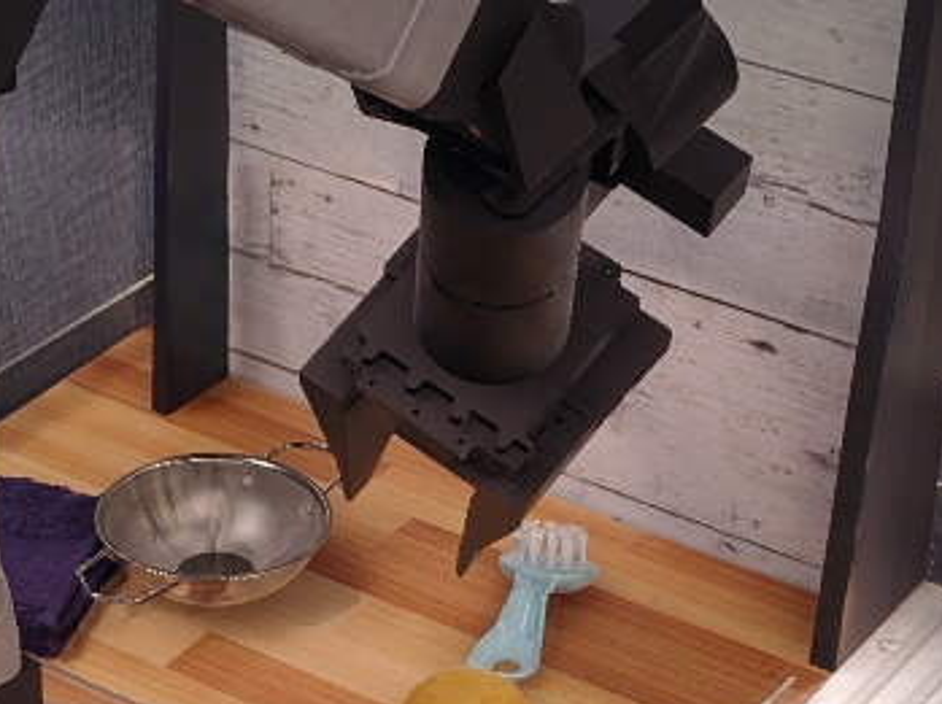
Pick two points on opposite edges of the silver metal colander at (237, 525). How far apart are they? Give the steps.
Real size ≈ 9.6 cm
Opposite edges: (100, 541), (334, 515)
Apparent size = √((334 - 100)² + (541 - 515)²) = 235 px
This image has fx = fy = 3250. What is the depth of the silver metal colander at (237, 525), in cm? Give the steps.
Depth = focal length · real size / apparent size = 3250 · 9.6 / 235 = 132.8 cm
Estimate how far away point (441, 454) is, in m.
1.18
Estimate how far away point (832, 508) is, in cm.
125.5
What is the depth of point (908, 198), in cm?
118.1
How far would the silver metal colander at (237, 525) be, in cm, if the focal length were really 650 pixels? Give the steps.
Depth = focal length · real size / apparent size = 650 · 9.6 / 235 = 26.6 cm
